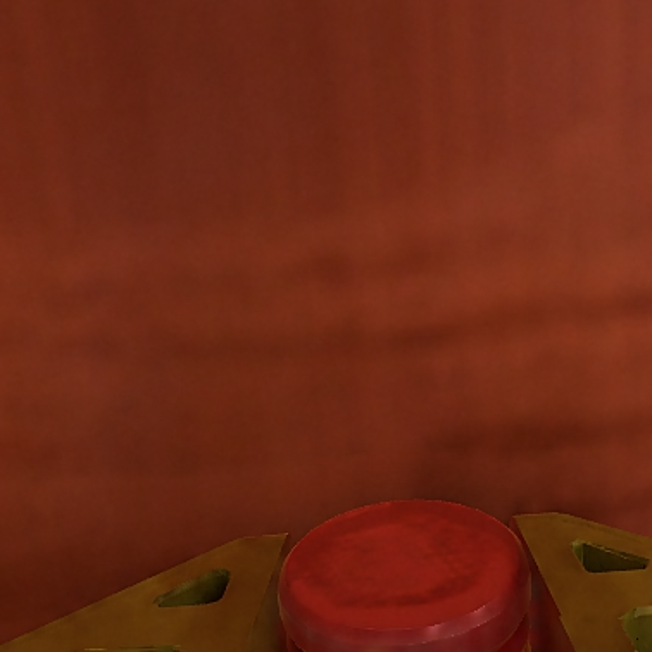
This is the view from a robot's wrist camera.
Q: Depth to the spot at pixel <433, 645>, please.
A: Approximately 7.3cm.
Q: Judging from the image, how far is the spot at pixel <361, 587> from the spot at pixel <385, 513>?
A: Approximately 1.2cm.
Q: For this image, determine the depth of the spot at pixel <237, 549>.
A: Approximately 8.6cm.
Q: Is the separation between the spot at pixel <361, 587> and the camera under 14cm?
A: Yes.
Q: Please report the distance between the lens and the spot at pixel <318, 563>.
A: Approximately 8.4cm.
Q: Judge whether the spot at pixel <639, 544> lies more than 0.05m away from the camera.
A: Yes.
